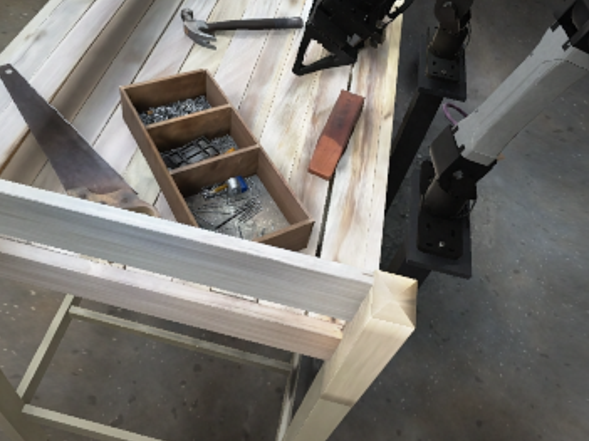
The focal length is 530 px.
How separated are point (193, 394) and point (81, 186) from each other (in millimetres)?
1251

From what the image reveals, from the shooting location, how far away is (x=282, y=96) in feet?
3.46

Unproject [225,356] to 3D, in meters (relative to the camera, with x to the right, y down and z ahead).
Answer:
(-0.217, 0.428, 1.653)

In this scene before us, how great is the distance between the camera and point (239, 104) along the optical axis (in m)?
1.02

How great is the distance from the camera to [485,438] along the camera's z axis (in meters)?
1.96

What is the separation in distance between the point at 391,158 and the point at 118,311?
1212 mm

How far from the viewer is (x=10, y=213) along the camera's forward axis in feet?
2.15

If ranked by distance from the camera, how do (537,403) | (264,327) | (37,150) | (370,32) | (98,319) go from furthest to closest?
(537,403), (98,319), (37,150), (264,327), (370,32)

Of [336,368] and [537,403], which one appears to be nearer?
[336,368]

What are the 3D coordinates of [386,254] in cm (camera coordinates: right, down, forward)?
(40.8, 14.9, 237.9)

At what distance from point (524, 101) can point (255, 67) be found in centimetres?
57.3

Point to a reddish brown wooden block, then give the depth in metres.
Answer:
[333,141], 0.966 metres

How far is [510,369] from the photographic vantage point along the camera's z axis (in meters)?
2.15

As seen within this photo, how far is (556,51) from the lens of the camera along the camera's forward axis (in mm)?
647

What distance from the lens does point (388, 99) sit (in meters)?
1.10

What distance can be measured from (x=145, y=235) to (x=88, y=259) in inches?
6.79

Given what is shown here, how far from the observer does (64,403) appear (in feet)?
5.78

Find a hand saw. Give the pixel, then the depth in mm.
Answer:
[76,151], 863 mm

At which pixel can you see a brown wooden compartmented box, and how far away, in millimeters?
(217, 170), 839 millimeters

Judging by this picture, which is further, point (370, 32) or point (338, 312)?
point (338, 312)
